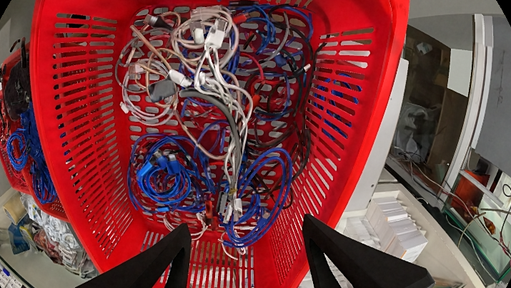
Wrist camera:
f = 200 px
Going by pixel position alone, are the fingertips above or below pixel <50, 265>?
above
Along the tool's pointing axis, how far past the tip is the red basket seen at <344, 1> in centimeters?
6.7 cm
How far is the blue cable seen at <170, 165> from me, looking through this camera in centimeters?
18.1 cm
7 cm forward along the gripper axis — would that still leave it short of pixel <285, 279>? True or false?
false
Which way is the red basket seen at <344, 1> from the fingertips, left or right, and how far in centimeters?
8.3 cm to the right
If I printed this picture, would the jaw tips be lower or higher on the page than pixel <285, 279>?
higher
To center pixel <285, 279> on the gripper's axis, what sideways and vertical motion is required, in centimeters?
4.8 cm to the right and 15.2 cm down
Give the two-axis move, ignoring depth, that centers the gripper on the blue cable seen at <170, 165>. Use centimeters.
7.3 cm to the left and 0.1 cm up
